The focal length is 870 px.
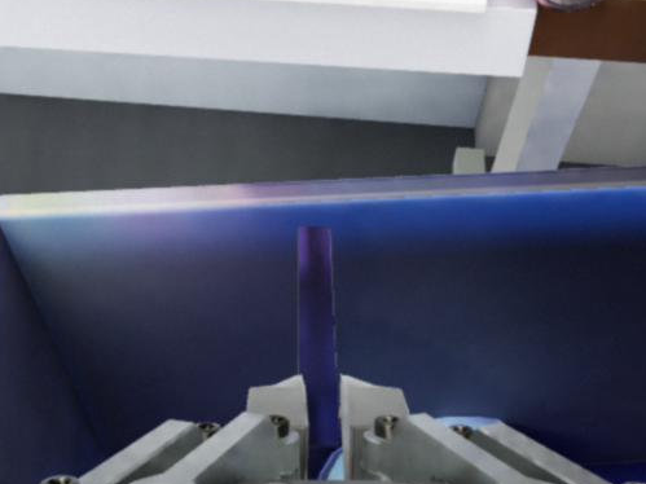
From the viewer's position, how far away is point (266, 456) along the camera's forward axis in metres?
0.151

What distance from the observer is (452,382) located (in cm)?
52.7

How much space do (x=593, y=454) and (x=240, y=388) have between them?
0.297m

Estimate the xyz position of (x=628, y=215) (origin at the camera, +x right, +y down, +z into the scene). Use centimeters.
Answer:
(13.5, -1.2, 39.1)

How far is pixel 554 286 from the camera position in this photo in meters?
0.439

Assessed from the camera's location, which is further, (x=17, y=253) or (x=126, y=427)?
(x=126, y=427)

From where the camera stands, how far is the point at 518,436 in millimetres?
145

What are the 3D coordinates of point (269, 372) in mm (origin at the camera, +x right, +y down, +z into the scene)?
(-30, 74, 495)

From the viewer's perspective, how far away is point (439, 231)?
0.388 m

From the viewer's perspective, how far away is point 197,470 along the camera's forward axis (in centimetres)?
12.7

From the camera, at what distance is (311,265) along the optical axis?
26.5cm

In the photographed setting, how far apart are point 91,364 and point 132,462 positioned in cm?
35.6

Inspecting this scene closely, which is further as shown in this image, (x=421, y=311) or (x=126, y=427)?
(x=126, y=427)

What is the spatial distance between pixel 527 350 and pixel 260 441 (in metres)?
0.373

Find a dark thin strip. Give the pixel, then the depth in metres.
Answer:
(312,293), 0.256 metres

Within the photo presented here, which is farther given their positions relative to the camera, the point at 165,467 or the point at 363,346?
the point at 363,346

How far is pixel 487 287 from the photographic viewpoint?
0.435m

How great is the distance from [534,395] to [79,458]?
0.280m
